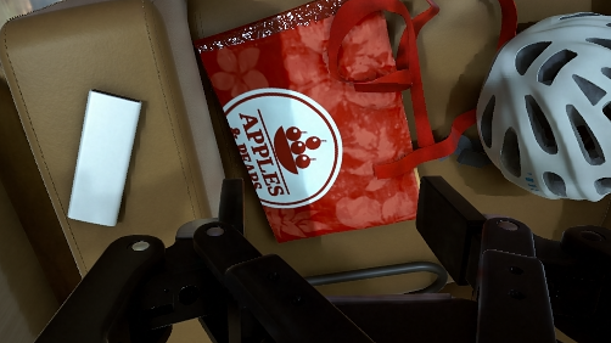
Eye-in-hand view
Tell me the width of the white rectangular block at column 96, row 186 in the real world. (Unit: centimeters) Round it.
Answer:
About 3 cm.
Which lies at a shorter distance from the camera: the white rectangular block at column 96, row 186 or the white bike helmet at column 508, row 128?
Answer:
Should be the white rectangular block.
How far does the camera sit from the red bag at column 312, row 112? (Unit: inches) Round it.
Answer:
Depth: 21 in.
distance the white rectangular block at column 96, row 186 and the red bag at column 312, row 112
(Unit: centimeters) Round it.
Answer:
Straight line: 28 cm.
